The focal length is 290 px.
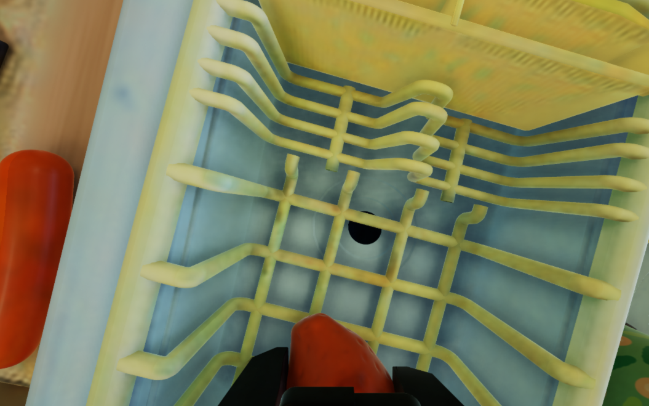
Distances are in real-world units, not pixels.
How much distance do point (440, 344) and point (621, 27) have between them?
0.131 m

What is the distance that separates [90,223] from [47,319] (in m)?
0.029

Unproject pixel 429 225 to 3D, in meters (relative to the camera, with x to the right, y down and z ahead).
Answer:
(0.049, 0.010, 0.133)

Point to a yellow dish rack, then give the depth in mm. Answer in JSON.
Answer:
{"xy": [541, 7], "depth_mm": 75}

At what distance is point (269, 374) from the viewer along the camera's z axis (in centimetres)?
9.4

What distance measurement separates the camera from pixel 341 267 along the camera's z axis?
0.409ft

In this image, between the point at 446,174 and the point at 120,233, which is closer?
the point at 120,233

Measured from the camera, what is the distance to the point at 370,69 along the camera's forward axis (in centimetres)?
10.0

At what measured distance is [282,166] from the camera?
0.132 m

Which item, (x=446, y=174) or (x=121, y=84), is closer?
(x=121, y=84)

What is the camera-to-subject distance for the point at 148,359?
75 mm

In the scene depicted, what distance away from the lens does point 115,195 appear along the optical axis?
0.263 feet

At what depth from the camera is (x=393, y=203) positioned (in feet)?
0.439

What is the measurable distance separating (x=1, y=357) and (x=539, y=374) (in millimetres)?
231

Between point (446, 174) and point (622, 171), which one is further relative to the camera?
point (446, 174)

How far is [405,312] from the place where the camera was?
5.30 inches

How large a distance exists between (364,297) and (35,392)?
111 millimetres

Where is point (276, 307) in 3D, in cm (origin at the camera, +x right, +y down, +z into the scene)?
(-2.0, 4.5, 12.6)
